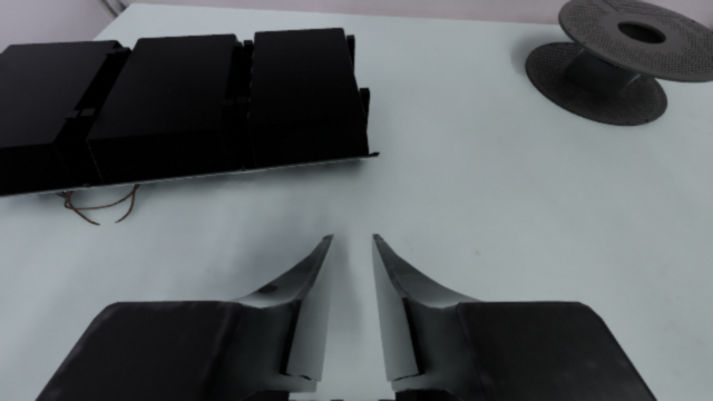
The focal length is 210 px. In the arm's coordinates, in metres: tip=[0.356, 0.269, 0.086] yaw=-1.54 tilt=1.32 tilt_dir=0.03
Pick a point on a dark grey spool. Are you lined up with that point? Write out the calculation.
Dark grey spool: at (615, 55)
Where the gripper would land if lowered straight down: (353, 256)
Error right in the image ~ 0.312 m
Error up in the image ~ 0.223 m
Image right, in the arm's axes = (cos(yaw), sin(yaw)) = (cos(-1.54), sin(-1.54)) = (0.031, -1.000)
Image up, in the arm's axes = (-sin(yaw), cos(yaw)) = (1.000, 0.031)
Move = error right * image right + error up * image up = 0.312 * (0.031, -1.000) + 0.223 * (1.000, 0.031) = (0.233, -0.305) m
New position = tip + move = (0.356, 0.269) + (0.233, -0.305) = (0.589, -0.036) m
Distance to move = sqrt(0.233**2 + (-0.305)**2) = 0.384 m
Lined up (within 0.02 m)? 0.384 >= 0.02, so no
